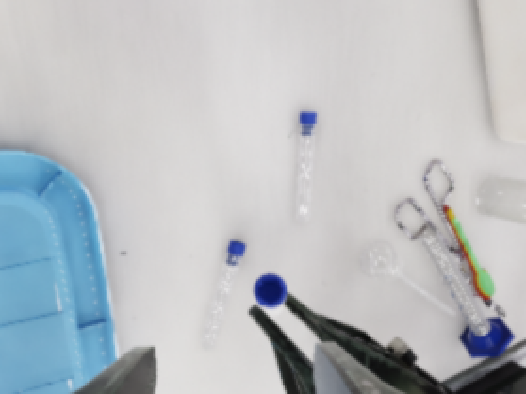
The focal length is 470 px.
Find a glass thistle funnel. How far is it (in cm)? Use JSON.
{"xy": [378, 266], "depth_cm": 44.9}
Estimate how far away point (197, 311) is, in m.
0.362
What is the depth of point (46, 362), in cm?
29.9
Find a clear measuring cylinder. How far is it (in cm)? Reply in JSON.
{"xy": [494, 332], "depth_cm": 52.4}
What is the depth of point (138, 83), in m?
0.298
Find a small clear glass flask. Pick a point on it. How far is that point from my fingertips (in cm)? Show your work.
Where the fingertips would meet: pixel (231, 343), depth ≈ 13.8 cm
Small clear glass flask: pixel (521, 200), depth ≈ 46.2 cm
Forward = object depth - fingertip depth = 46.2 - 13.8 = 32.4 cm
Right of the fingertips ≈ 26.3 cm
Down from the fingertips ≈ -6.6 cm
Straight-line distance = sqrt(forward^2 + right^2 + down^2) = sqrt(32.4^2 + 26.3^2 + (-6.6)^2) = 42.2 cm
